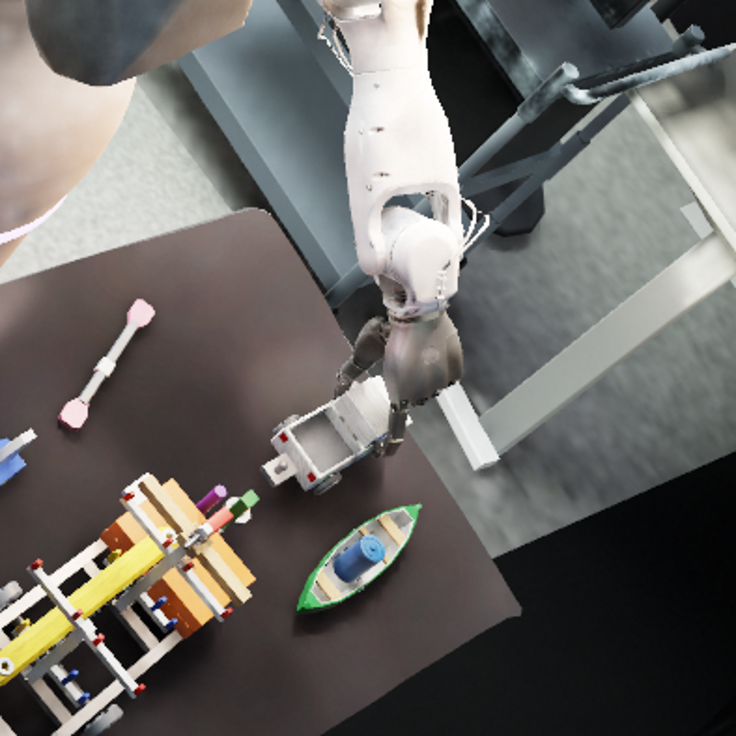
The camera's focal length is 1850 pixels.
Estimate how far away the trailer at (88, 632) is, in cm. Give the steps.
True size: about 15.1 cm
Opposite edges: (33, 564), (138, 694)
Apparent size = sqrt((138 - 33)^2 + (694 - 564)^2) = 167 px
Distance = focal length * true size / apparent size = 1850 * 15.1 / 167 = 167.3 cm
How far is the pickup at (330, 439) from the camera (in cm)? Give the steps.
True size: about 7.4 cm
Opposite edges: (313, 411), (347, 466)
Apparent size = sqrt((347 - 313)^2 + (466 - 411)^2) = 65 px
Distance = focal length * true size / apparent size = 1850 * 7.4 / 65 = 210.6 cm
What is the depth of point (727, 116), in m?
3.046
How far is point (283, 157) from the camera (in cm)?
330.6
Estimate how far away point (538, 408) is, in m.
3.315
